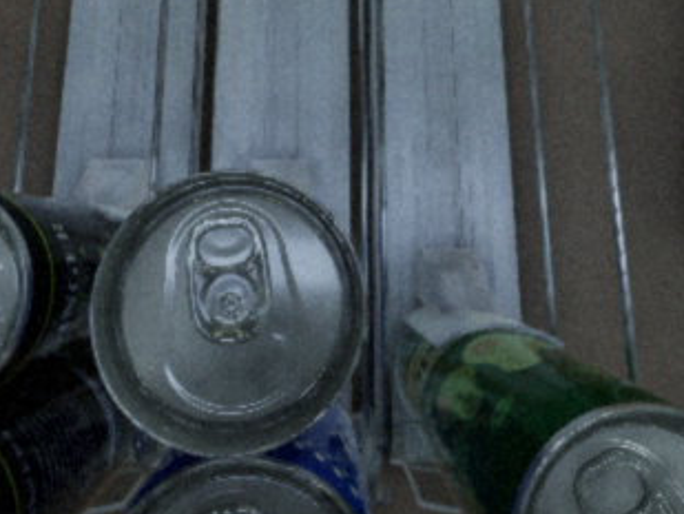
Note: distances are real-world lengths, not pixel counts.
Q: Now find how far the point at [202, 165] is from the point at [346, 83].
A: 0.080 m
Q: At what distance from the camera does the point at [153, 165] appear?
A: 0.155 m
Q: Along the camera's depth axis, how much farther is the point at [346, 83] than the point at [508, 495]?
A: 0.119 m
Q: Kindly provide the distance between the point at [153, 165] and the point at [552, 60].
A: 0.203 m
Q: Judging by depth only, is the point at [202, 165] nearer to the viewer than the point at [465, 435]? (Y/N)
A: N
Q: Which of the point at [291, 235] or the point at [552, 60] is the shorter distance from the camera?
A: the point at [291, 235]
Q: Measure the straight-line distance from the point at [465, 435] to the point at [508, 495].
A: 0.024 m
